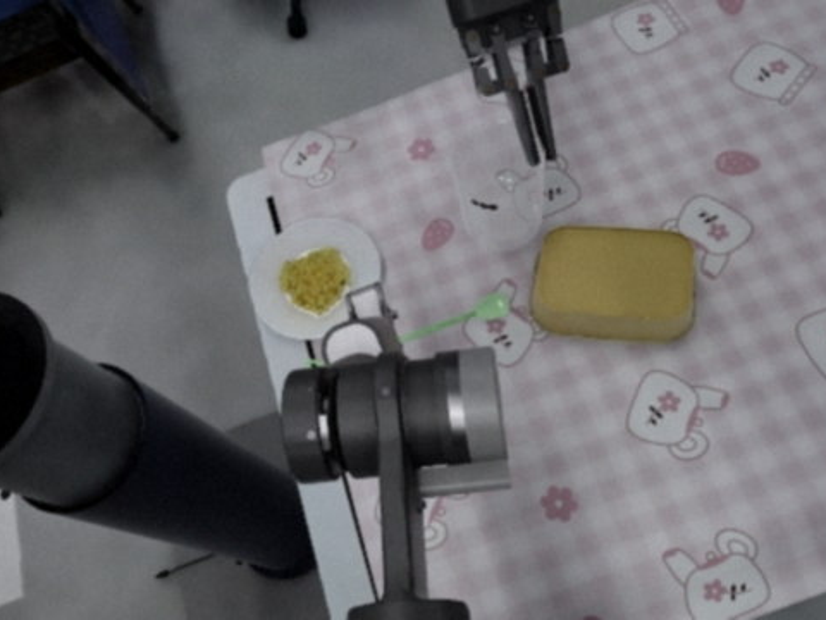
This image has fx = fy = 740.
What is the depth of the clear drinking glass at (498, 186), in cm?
67.8
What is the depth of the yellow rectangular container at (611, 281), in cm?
74.9
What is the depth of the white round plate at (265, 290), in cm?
86.1
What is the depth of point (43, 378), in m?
0.671
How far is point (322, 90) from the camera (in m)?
2.029
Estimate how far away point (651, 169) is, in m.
0.851
